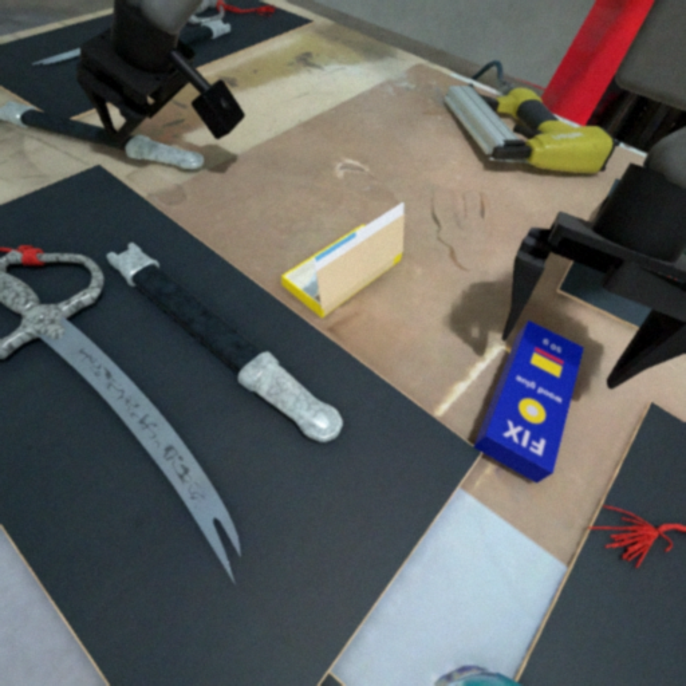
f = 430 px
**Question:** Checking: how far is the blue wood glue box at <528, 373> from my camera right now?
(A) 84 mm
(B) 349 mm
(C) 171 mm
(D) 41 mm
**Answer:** (B) 349 mm

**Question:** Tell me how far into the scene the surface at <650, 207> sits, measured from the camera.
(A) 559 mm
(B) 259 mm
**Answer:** (B) 259 mm

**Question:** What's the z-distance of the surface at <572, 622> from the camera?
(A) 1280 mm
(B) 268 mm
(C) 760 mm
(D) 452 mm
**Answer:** (B) 268 mm

